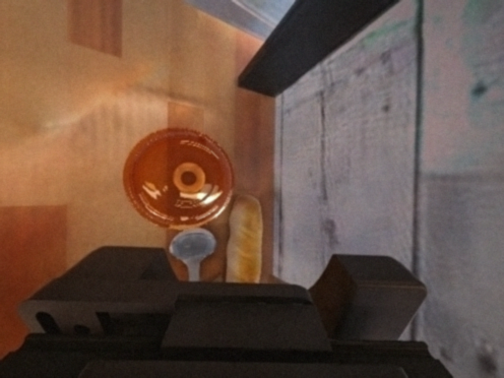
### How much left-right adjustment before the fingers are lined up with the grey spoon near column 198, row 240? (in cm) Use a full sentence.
Measured sideways from the fingers, the position of the grey spoon near column 198, row 240 is 4.2cm to the left.

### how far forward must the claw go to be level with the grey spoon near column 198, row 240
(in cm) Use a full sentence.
The axial distance from the jaws to the grey spoon near column 198, row 240 is 1.2cm.

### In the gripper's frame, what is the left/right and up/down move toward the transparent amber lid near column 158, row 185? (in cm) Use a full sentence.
Aligning the claw with the transparent amber lid near column 158, row 185 in the gripper's frame takes 6.3cm to the left and 8.6cm up.

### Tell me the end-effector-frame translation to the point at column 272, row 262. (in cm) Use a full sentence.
The fingertips will meet the point at column 272, row 262 after a gripper-frame move of 2.9cm to the right, 1.8cm down and 3.5cm forward.

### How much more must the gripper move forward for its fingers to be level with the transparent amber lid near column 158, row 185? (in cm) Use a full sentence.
For the fingertips to be even with the transparent amber lid near column 158, row 185, the arm must advance 0.7cm.

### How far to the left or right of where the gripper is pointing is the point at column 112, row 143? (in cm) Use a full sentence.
The sideways correction needed to align the end effector with the point at column 112, row 143 is 9.7cm to the left.

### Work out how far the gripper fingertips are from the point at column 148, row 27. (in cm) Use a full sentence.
The point at column 148, row 27 sits 22.3cm from the gripper's fingertips.

